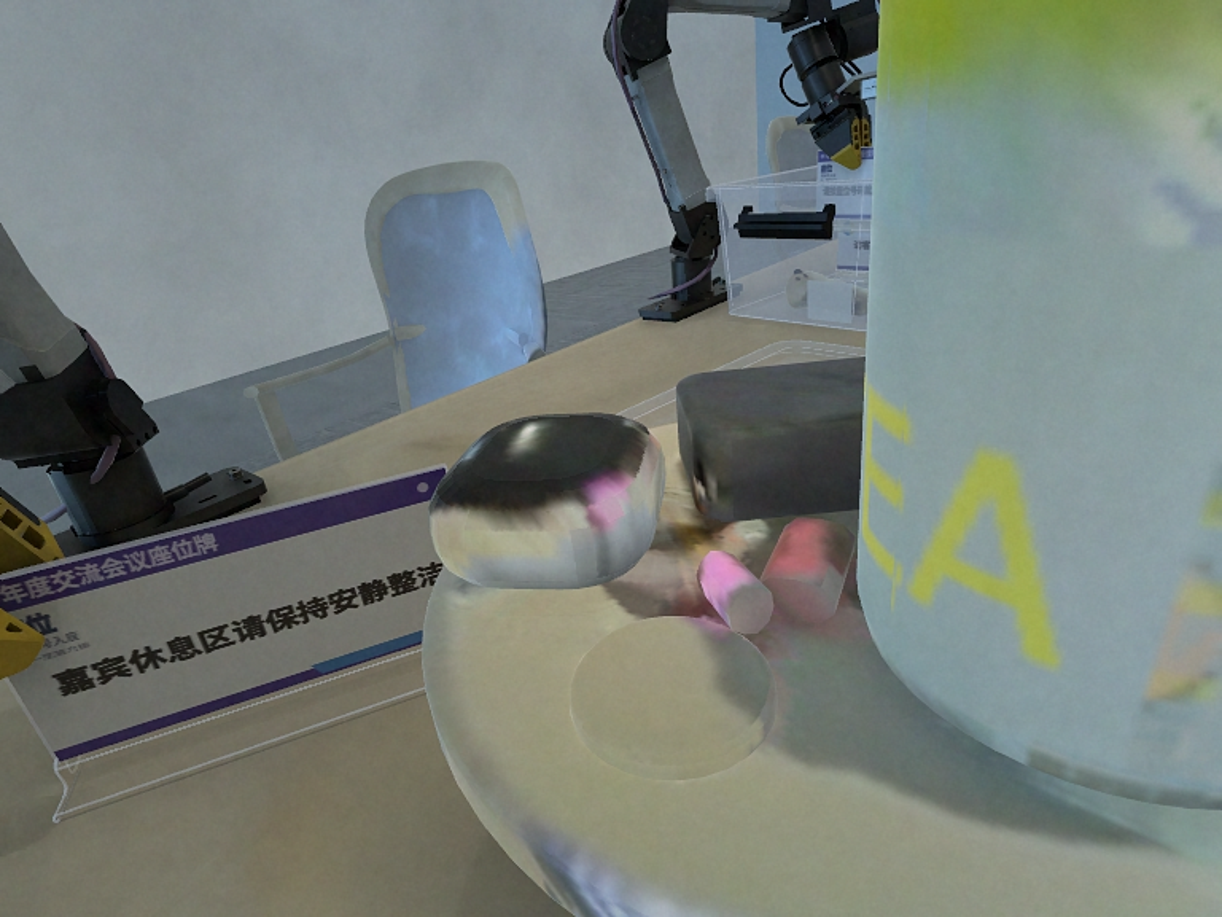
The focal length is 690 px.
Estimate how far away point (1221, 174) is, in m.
0.06
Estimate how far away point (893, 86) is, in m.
0.09
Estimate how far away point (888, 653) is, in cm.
11.9
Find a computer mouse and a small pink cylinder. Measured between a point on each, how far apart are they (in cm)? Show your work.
Computer mouse: at (522, 505), depth ≈ 14.4 cm
Small pink cylinder: at (726, 577), depth ≈ 13.8 cm
Offset across the image ≈ 4.4 cm
Depth offset = 14.4 - 13.8 = 0.6 cm
Straight-line distance = √(offset across the image² + depth offset²) = √(4.4² + 0.6²) = 4.4 cm
